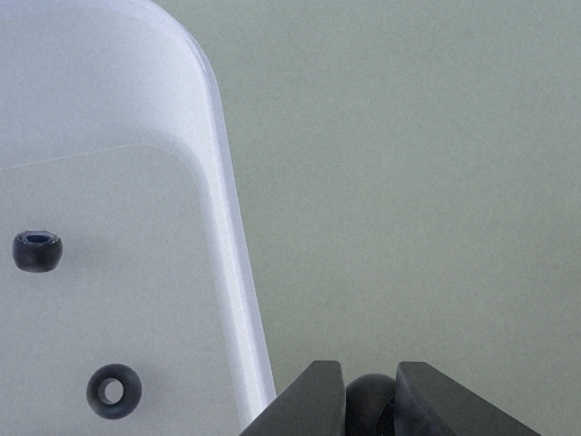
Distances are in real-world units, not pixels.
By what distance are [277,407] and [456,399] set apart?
0.02 m

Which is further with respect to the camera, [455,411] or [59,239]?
[59,239]

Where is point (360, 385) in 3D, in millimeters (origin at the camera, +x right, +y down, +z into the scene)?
(10, 25, 109)

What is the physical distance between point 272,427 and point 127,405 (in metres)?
0.12

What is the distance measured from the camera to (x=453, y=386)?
0.10 metres

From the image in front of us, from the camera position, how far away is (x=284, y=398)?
90 mm

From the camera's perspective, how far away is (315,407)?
0.09 metres

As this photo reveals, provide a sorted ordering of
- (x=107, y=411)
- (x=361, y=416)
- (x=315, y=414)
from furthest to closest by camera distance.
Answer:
(x=107, y=411)
(x=361, y=416)
(x=315, y=414)

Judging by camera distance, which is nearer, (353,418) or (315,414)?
(315,414)

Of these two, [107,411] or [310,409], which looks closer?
[310,409]

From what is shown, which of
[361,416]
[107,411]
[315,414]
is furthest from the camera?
[107,411]

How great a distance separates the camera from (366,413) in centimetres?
10.5

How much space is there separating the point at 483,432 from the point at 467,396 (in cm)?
1.2

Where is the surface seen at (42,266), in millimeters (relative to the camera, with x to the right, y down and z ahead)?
(-64, 13, 194)

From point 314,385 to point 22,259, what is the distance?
0.12m

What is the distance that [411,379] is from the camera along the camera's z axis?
0.10 meters

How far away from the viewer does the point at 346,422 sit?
106mm

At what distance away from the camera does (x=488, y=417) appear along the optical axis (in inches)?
3.31

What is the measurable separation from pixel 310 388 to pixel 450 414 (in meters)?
0.02

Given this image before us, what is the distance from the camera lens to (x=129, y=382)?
191 mm

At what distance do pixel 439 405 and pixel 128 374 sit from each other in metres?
0.12

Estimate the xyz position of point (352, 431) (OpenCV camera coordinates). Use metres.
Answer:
(0.009, 0.030, 0.106)

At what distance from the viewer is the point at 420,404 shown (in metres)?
0.09
